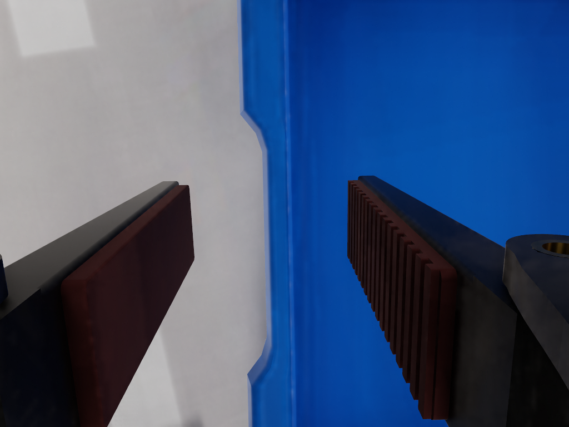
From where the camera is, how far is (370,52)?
8.72 inches

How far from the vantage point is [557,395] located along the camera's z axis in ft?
0.14

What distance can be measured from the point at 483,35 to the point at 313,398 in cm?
19.9

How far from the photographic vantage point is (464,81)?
23.1cm

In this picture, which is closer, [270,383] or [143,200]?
[143,200]

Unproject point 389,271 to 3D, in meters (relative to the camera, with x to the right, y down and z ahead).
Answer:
(0.018, 0.010, 0.079)

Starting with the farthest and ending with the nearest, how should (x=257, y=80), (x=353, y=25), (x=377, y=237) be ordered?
(x=353, y=25), (x=257, y=80), (x=377, y=237)

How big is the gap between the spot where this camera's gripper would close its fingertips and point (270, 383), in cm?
5.5

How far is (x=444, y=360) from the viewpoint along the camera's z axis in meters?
0.06

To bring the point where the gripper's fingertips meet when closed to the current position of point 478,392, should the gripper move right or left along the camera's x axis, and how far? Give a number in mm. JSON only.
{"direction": "right", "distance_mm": 25}

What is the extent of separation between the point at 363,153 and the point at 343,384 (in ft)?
0.38

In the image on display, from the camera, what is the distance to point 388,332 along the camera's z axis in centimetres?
8.1

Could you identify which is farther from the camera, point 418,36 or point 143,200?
point 418,36

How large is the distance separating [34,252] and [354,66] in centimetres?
18.6

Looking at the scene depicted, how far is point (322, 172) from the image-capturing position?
22.1 centimetres

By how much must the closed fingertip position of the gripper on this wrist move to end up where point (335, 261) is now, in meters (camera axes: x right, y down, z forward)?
(0.029, 0.021, 0.099)

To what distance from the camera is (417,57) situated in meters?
0.23

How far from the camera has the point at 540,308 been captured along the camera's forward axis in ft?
0.12

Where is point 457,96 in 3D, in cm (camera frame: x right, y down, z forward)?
(8.6, -5.8, 23.0)

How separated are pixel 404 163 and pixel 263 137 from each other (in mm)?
108

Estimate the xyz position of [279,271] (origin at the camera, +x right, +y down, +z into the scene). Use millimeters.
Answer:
(-2, 18, 143)

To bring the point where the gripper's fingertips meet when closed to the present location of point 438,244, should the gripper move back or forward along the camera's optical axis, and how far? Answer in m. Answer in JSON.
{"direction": "back", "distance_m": 0.061}

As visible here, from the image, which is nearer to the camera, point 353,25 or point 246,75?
point 246,75

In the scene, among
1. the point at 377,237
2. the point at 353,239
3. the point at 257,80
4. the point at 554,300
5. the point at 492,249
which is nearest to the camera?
the point at 554,300

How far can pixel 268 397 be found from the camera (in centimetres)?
14.5

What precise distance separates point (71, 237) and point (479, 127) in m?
0.21
